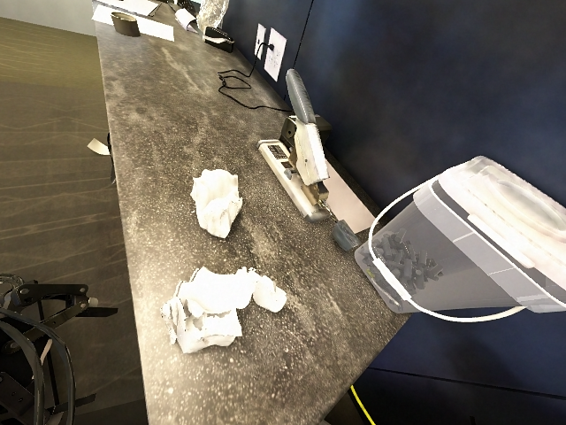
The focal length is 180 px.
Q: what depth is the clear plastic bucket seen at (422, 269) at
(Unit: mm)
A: about 285 mm
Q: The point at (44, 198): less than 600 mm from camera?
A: nope
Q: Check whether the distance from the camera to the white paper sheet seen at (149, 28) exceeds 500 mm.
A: yep
